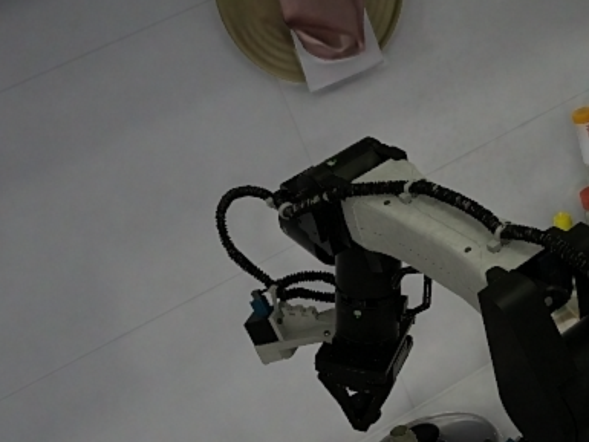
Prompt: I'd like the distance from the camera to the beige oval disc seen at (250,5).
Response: Looks like 112.4 centimetres.

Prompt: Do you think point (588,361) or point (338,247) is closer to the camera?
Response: The closer one is point (588,361).

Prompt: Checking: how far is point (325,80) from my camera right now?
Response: Its depth is about 116.0 centimetres.

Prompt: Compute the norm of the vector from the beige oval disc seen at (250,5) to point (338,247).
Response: 42.3 centimetres or so.

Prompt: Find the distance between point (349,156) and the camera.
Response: Approximately 78.5 centimetres.

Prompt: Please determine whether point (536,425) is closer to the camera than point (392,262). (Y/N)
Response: Y

